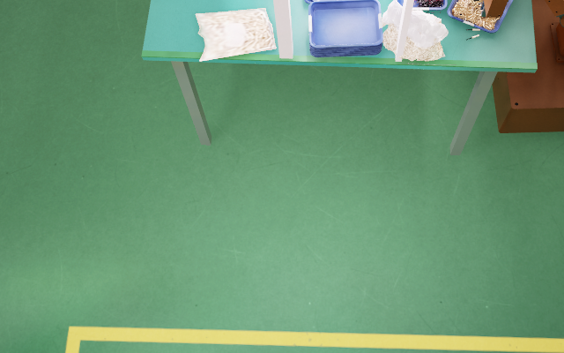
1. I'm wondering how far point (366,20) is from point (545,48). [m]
roughly 0.94 meters
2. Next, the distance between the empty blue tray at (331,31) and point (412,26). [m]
roughly 0.25 meters
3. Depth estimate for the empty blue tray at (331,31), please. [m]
roughly 2.15 meters
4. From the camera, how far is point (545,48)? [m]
roughly 2.71 meters
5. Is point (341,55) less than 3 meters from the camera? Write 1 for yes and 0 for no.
1
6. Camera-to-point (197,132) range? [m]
roughly 2.82 meters
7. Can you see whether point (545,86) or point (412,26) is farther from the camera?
point (545,86)
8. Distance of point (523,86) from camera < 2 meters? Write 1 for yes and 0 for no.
0
